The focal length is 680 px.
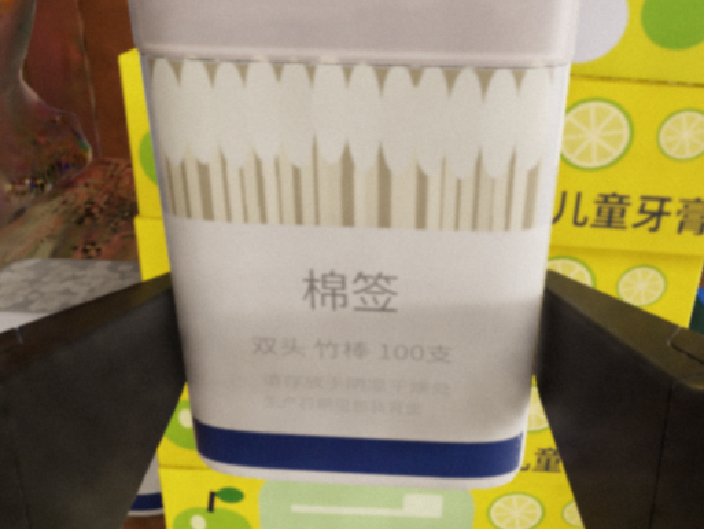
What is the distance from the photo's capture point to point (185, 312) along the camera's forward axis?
105 millimetres

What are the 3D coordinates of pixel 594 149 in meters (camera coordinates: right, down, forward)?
(0.056, -0.026, 0.151)

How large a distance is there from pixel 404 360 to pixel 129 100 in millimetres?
101

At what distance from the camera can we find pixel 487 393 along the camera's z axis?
0.342 feet

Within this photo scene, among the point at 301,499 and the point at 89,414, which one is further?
the point at 301,499

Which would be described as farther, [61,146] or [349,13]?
[61,146]

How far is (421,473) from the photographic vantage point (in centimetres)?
11.3

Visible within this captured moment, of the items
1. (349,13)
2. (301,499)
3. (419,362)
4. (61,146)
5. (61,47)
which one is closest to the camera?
(349,13)

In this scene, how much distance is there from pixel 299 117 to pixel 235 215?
0.017 metres

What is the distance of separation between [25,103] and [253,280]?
1.531 ft

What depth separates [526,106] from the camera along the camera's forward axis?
0.083 metres

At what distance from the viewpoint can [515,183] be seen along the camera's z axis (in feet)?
0.288

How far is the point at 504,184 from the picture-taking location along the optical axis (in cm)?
8.8

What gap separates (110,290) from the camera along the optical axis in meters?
0.225

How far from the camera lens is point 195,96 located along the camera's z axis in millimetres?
87

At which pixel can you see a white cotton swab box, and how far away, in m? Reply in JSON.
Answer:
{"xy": [365, 275], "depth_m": 0.096}

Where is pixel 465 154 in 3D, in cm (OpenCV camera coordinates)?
(1.5, -1.4, 8.6)

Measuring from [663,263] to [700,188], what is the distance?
0.022m
